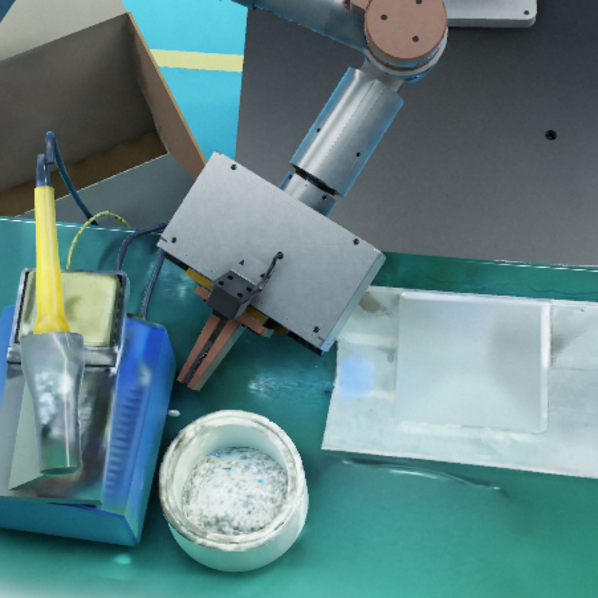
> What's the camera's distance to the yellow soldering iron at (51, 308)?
90.3 cm
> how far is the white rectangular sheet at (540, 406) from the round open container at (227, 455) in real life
23.4 cm
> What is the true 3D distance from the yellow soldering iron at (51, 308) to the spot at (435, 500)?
31.1 cm
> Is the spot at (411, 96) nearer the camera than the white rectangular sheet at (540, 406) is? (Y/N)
N
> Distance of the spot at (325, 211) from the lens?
101.1 cm
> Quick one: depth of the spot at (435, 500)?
100.4 cm
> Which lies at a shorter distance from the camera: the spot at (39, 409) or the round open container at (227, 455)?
the spot at (39, 409)
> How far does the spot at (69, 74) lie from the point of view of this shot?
173.7 cm
